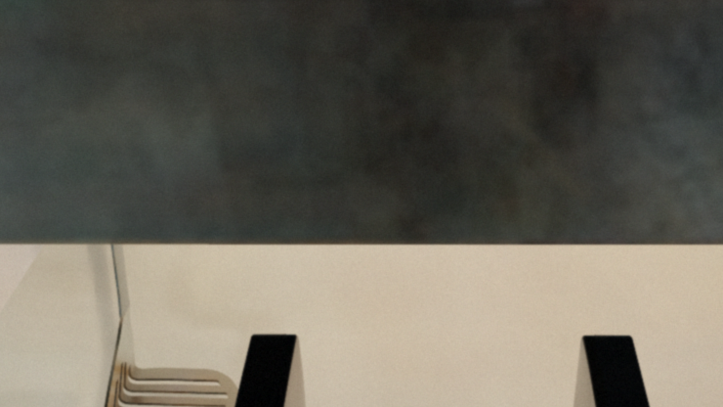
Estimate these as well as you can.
**Question:** How far ahead of the fingertips is the spot at pixel x=149, y=69, measured along the gripper's pointing direction? Report lengths in mm.
**Answer:** 37

**Question:** The spot at pixel x=149, y=69 is on the left or the right of the end effector?
**Answer:** left

**Question:** How far off is the spot at pixel x=380, y=91 from the hand's fingertips? Report lengths in mm.
**Answer:** 48

